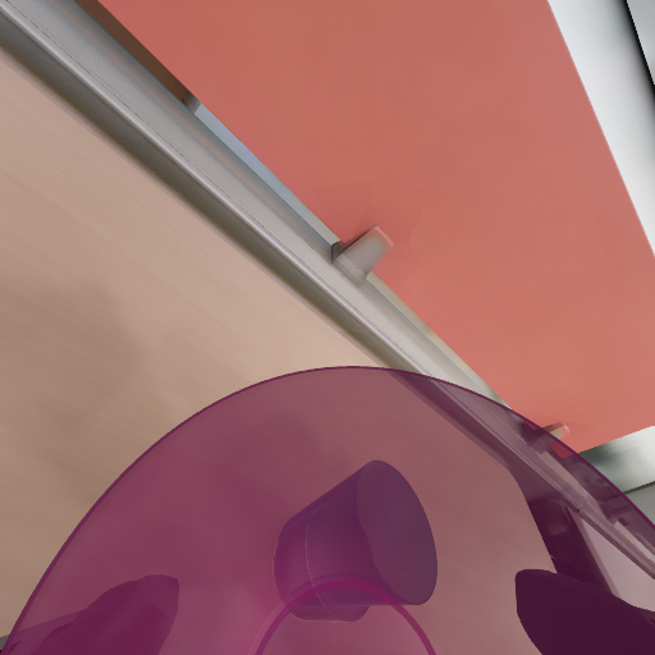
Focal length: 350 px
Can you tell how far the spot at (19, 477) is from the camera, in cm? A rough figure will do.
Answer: 16cm
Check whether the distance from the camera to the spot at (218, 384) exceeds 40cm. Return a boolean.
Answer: false
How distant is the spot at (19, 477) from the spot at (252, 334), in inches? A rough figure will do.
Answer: 8in
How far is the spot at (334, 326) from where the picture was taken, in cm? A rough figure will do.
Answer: 53cm
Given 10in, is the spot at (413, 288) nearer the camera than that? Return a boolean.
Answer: false
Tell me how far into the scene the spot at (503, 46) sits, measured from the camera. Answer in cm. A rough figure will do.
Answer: 35cm
